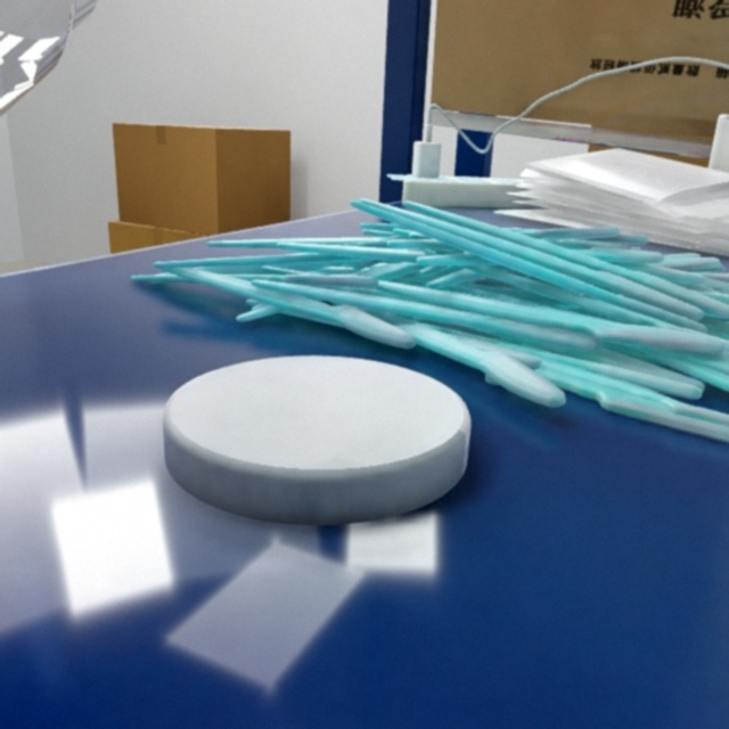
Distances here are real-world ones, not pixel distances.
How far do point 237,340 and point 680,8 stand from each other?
63.8 centimetres

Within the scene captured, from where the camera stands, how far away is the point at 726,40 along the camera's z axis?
26.17 inches

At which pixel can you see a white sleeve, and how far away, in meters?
(617, 173), 0.611 meters

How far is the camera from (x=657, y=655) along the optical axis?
116 millimetres

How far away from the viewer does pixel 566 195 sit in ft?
2.178

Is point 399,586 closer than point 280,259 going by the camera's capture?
Yes

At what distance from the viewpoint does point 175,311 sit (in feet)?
1.027

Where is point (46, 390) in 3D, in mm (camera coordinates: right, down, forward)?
(-101, 8, 217)

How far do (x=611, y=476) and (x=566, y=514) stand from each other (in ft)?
0.085

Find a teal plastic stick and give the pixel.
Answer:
[633, 319]

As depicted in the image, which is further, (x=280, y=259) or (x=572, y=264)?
(x=280, y=259)

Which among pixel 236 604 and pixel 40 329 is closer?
pixel 236 604

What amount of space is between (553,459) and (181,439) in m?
0.097

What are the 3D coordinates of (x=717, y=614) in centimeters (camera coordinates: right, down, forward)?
(6.6, 4.6, 12.7)

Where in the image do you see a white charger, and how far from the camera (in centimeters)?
[429, 166], 80.4 centimeters

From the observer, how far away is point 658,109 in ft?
2.321

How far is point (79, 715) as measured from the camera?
0.100 metres

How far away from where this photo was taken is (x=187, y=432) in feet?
0.534

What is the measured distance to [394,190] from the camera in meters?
0.881
